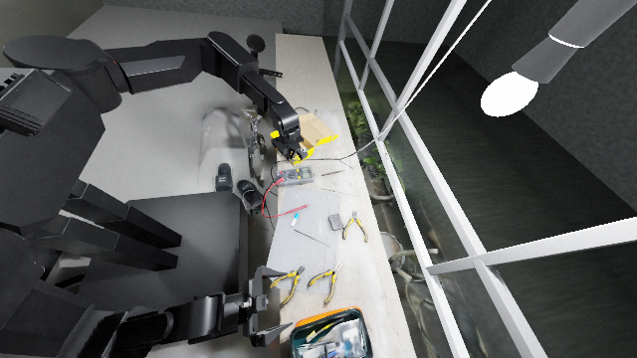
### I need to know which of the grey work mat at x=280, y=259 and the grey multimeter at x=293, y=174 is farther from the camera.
The grey multimeter is the farther one.

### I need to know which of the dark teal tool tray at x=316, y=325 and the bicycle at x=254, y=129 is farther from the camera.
The bicycle is the farther one.

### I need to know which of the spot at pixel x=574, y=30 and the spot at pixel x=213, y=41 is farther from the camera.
The spot at pixel x=213, y=41 is the farther one.

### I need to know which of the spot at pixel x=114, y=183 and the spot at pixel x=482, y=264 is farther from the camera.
The spot at pixel x=114, y=183 is the farther one.

